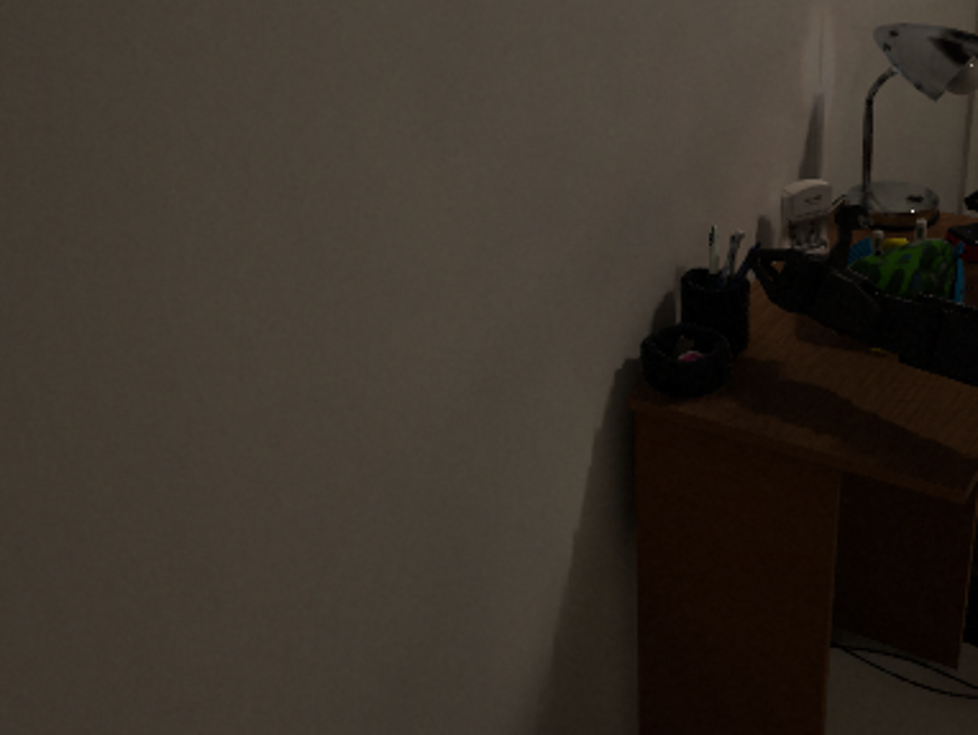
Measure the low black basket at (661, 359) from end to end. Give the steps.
True size ≈ 10.5 cm
Opposite edges: (640, 361), (731, 361)
Size in the image = 731 - 640 = 91 px
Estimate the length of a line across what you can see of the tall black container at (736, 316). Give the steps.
True size ≈ 8.3 cm
Opposite edges: (681, 311), (750, 311)
Size in the image = 750 - 681 = 69 px
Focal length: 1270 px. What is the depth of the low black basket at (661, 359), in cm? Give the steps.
Depth = focal length · true size / size in the image = 1270 · 10.5 / 91 = 146.5 cm
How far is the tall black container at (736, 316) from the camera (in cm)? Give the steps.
Depth = focal length · true size / size in the image = 1270 · 8.3 / 69 = 152.8 cm
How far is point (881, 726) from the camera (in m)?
2.071
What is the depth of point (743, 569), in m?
1.495
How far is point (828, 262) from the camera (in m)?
1.442
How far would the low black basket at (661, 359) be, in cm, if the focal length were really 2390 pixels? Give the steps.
Depth = focal length · true size / size in the image = 2390 · 10.5 / 91 = 275.8 cm
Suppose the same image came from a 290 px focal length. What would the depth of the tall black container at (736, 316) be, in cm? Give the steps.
Depth = focal length · true size / size in the image = 290 · 8.3 / 69 = 34.9 cm
